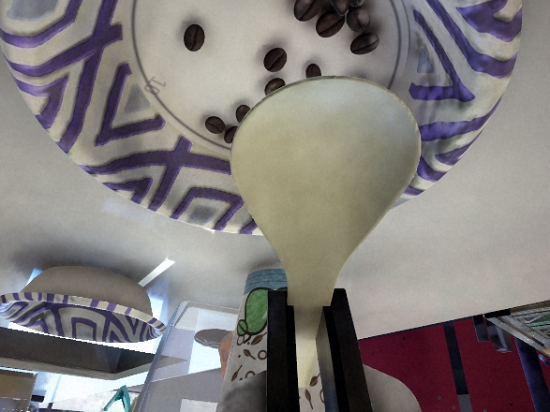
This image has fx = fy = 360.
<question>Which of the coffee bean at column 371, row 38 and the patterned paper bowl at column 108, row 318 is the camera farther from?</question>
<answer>That would be the patterned paper bowl.</answer>
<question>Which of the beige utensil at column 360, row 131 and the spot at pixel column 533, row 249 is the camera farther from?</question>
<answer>That would be the spot at pixel column 533, row 249.</answer>
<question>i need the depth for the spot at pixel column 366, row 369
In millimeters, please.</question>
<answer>The spot at pixel column 366, row 369 sits about 87 millimeters away.</answer>
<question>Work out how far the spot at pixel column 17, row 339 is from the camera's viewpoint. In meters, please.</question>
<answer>0.991 meters from the camera.</answer>
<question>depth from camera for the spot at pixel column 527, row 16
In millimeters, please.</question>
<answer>It's about 120 millimeters away.</answer>
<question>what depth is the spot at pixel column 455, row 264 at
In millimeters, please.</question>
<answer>Maybe 277 millimeters.</answer>
